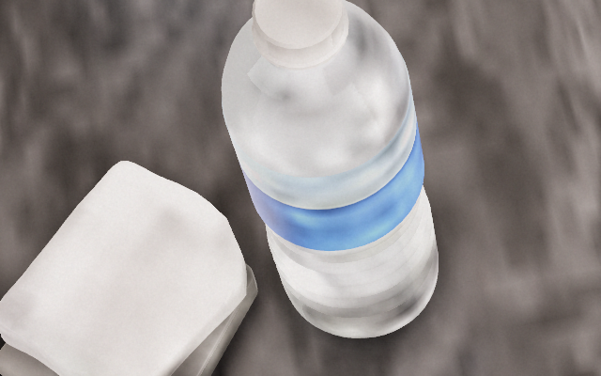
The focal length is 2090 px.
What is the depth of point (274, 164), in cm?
68.4
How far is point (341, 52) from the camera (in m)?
0.66
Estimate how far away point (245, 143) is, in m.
0.69
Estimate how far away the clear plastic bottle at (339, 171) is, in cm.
73.2
